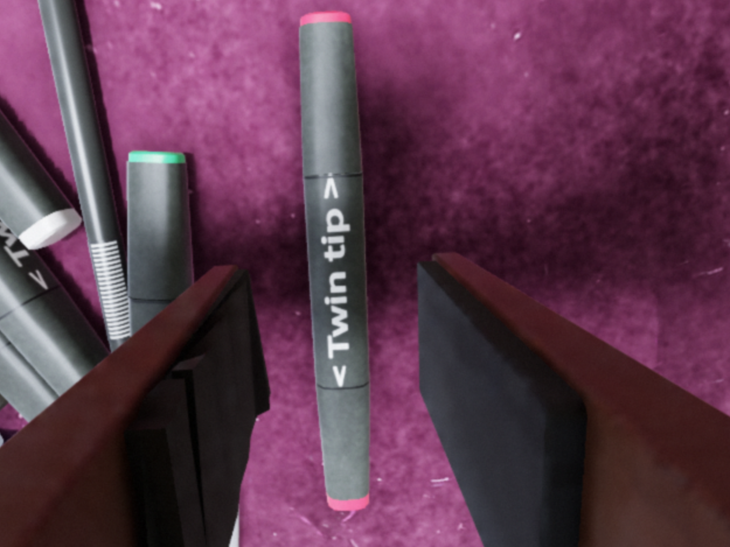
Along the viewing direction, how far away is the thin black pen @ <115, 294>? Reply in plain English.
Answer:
About 9.1 cm.
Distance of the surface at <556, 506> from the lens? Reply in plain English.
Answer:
About 3.3 cm.
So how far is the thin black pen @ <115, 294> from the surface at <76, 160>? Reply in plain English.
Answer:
It's about 3.8 cm.
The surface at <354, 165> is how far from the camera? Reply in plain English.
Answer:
Close to 8.3 cm.
